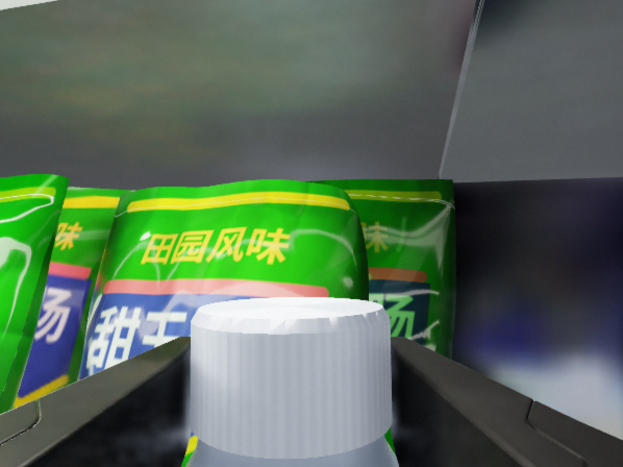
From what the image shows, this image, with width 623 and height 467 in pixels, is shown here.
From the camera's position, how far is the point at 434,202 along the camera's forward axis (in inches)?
7.69

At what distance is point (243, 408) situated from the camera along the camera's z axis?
0.066 meters

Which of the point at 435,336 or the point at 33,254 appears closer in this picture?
the point at 33,254

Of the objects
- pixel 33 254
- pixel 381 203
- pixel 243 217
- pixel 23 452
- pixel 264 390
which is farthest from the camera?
pixel 381 203

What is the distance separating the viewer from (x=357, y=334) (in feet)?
0.228

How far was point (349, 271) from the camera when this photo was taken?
15.3 centimetres

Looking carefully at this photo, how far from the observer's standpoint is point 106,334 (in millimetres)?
158

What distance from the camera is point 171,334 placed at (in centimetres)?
14.7

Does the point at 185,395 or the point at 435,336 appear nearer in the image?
the point at 185,395

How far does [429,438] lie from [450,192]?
14.8cm

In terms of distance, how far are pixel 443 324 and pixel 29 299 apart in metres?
0.147

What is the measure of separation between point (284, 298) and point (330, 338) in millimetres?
33

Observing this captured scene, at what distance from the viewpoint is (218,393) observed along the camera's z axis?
0.225ft

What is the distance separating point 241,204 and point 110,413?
13.1 centimetres

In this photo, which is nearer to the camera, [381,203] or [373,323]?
[373,323]

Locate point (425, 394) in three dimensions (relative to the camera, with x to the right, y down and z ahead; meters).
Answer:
(0.016, 0.023, 0.063)

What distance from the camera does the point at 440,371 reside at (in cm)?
6.6

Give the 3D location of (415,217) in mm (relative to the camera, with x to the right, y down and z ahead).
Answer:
(44, -7, 190)

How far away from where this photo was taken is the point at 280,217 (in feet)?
0.550

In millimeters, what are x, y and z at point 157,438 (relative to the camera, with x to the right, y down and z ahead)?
(-23, 30, 66)

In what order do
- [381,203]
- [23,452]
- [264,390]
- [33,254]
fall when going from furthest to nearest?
[381,203] → [33,254] → [264,390] → [23,452]

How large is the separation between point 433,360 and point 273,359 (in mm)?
26

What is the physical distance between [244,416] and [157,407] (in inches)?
0.51
